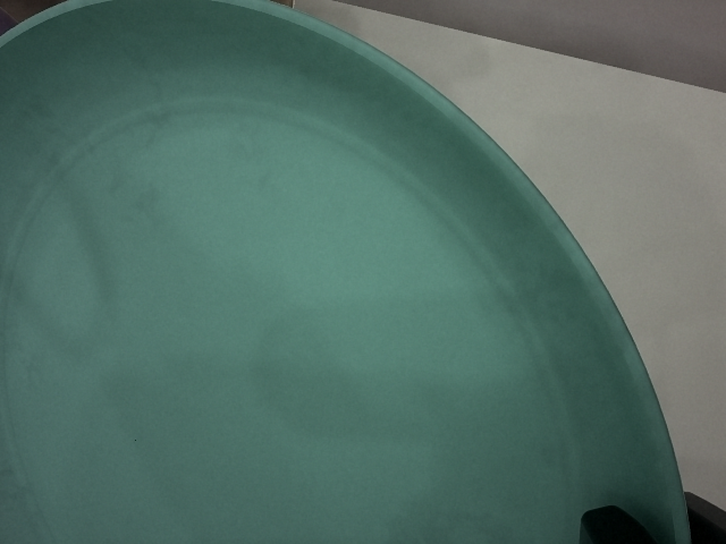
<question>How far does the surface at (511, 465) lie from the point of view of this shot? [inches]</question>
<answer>5 inches</answer>
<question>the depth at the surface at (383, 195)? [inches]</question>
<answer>5 inches</answer>
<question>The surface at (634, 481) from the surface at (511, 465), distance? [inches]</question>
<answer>1 inch</answer>
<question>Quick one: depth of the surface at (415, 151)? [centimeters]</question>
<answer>12 centimeters</answer>
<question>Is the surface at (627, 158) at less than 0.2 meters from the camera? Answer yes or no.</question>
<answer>no</answer>
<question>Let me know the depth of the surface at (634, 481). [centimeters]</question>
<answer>11 centimeters</answer>
